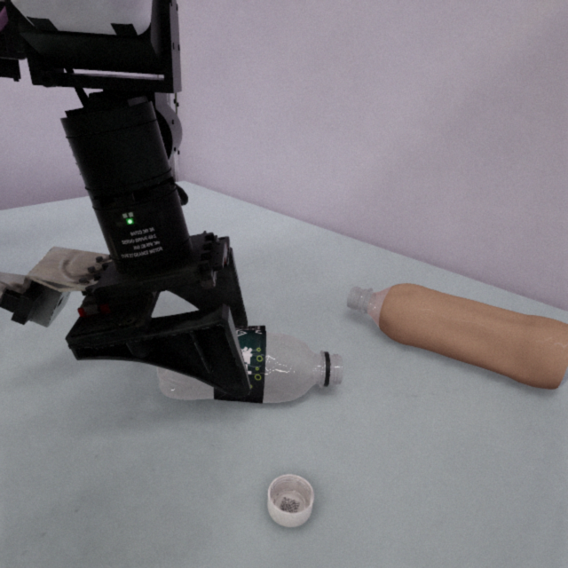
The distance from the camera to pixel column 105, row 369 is 40.6 centimeters.
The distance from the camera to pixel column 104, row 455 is 32.0 centimeters.
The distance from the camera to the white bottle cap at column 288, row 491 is 30.1 centimeters.
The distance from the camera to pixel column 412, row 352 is 46.9 centimeters.
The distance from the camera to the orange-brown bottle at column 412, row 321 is 44.7 centimeters.
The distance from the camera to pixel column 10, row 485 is 29.3 centimeters.
